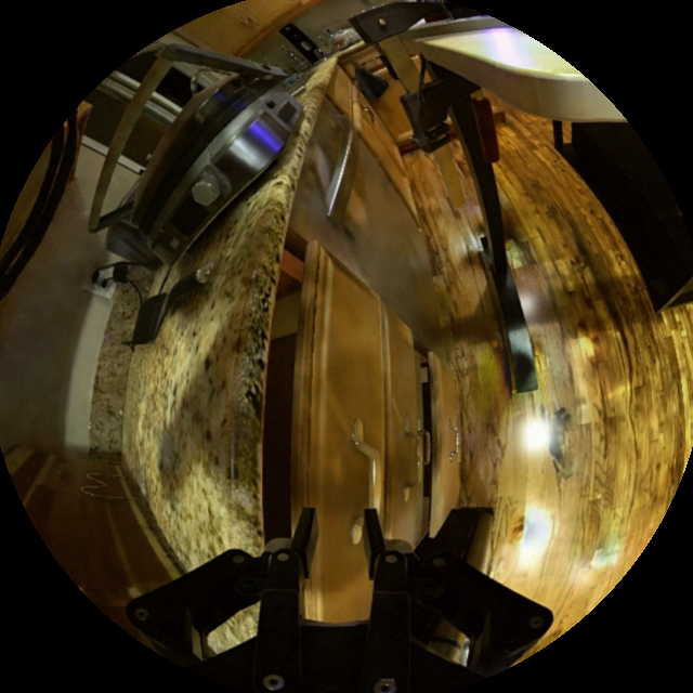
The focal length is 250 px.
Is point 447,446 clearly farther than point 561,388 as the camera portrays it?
No

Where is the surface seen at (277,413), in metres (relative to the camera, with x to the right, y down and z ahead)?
(-0.108, 0.105, 0.371)

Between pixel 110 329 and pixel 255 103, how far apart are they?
0.655m

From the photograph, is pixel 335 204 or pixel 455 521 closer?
pixel 335 204

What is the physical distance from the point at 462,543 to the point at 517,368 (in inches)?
22.89

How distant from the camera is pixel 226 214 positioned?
0.893ft

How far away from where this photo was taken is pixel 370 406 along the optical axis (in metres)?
0.256

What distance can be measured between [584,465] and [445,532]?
556 mm

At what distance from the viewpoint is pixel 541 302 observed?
75.3 centimetres

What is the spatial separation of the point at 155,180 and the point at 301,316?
283 millimetres

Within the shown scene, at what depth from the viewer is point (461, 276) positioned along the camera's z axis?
3.214 ft

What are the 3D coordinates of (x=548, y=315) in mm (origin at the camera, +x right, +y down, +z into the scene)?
(775, -118, 729)

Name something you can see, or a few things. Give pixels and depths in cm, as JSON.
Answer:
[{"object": "sandwich maker", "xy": [172, 194], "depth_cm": 22.3}, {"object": "black spatula", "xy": [144, 329], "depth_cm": 34.6}]

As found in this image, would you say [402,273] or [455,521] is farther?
[455,521]

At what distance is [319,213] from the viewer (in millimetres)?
307

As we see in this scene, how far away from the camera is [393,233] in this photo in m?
0.587

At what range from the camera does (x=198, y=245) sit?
12.30 inches

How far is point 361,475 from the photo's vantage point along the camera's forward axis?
0.717 ft
